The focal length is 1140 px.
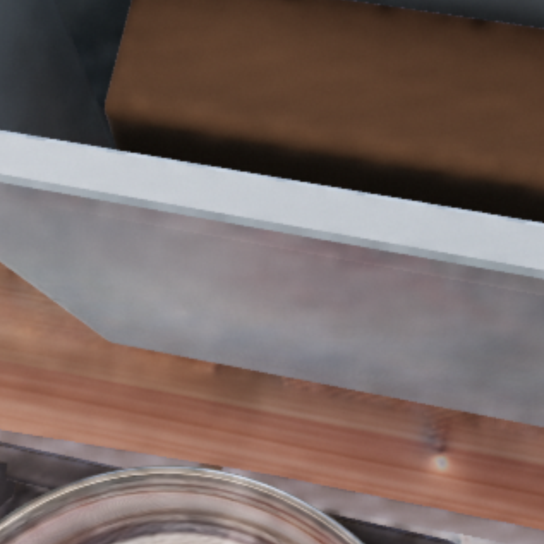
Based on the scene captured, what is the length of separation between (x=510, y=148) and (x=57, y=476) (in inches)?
5.47

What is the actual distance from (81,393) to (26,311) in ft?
0.079

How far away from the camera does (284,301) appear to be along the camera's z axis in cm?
14.0

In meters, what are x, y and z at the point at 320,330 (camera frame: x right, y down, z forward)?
(0.006, 0.008, 0.156)

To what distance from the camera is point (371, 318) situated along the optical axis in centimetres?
14.1

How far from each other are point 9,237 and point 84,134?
0.133 ft

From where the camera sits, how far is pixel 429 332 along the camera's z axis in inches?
5.59

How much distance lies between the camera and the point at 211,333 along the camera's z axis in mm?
178

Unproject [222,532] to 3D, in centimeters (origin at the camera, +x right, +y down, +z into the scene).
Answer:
(-1.0, 5.0, 21.9)

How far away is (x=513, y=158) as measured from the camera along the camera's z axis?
126mm

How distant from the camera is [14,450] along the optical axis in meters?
0.234

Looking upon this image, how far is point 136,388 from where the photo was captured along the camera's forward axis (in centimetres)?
26.1

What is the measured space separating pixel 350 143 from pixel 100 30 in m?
0.044

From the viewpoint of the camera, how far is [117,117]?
12.9 centimetres

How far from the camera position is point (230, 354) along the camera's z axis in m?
0.198

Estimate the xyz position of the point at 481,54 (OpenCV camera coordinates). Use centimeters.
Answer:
(2.3, -2.5, 13.0)

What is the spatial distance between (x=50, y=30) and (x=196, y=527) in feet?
0.361
